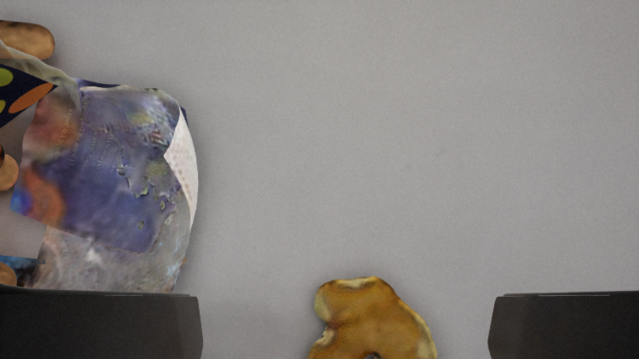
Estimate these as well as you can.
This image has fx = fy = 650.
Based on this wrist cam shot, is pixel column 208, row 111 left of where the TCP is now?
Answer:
yes
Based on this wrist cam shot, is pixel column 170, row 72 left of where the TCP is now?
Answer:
yes
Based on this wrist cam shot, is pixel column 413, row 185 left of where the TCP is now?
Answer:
no
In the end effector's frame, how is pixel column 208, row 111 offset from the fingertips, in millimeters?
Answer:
You'd move 41 mm to the left, 13 mm down and 111 mm forward.
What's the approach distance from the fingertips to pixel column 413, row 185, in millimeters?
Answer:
I'd say 93 mm.
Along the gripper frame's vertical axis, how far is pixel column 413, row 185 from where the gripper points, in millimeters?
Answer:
In the gripper's frame, the vertical correction needed to align with pixel column 413, row 185 is 31 mm down.
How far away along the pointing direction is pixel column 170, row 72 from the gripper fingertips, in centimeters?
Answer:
12.2 cm along the approach axis.
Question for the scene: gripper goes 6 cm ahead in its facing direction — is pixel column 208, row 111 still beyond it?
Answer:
yes
